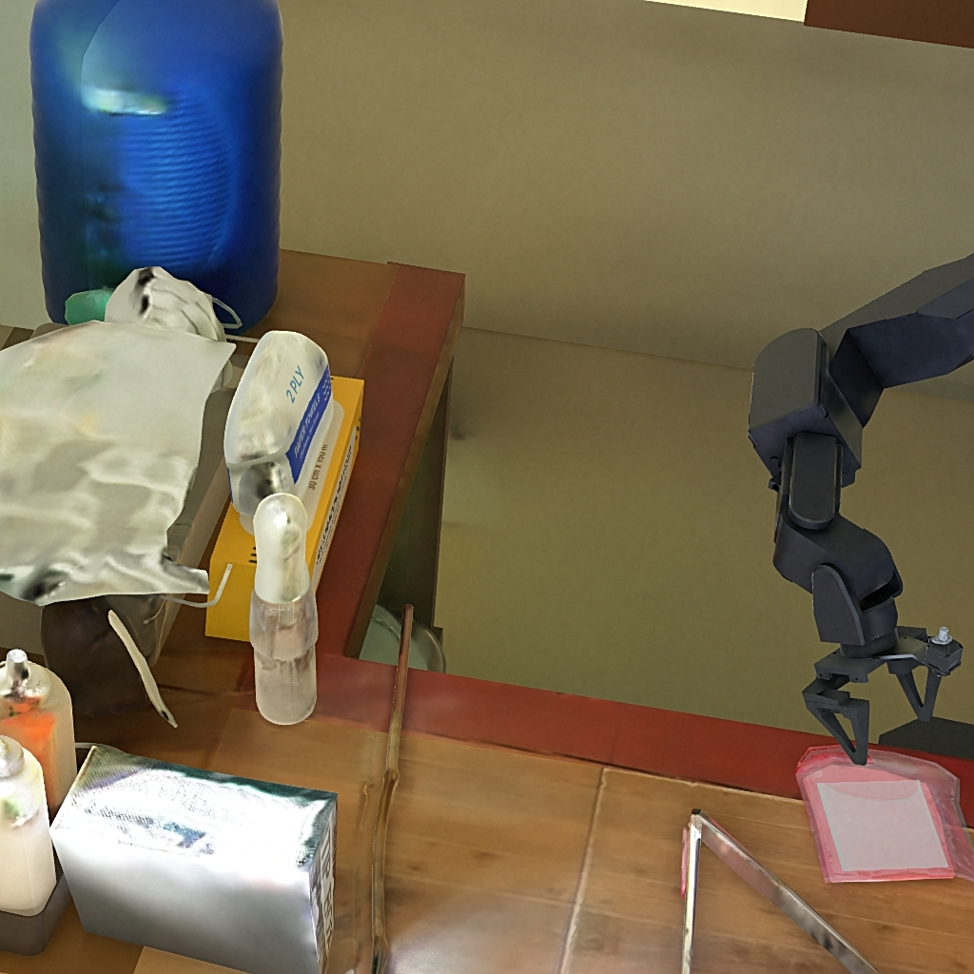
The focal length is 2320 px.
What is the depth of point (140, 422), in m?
2.551
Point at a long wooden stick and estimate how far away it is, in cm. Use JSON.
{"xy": [399, 694], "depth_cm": 249.1}
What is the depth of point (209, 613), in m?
2.540
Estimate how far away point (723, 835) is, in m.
2.343
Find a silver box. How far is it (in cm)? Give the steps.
Position in the image: (153, 824)
Endpoints: (51, 836), (334, 891)
Span in the image = sqrt((334 - 51)**2 + (891 - 836)**2) = 288 px
True span ~ 26.7 cm
Distance = focal length * true span / span in the image = 2320 * 26.7 / 288 = 215.1 cm
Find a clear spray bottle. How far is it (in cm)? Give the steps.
Position in the image: (290, 589)
Endpoints: (250, 608), (316, 608)
Span in the image = 316 - 250 = 66 px
True span ~ 6.8 cm
Distance = focal length * true span / span in the image = 2320 * 6.8 / 66 = 239.0 cm
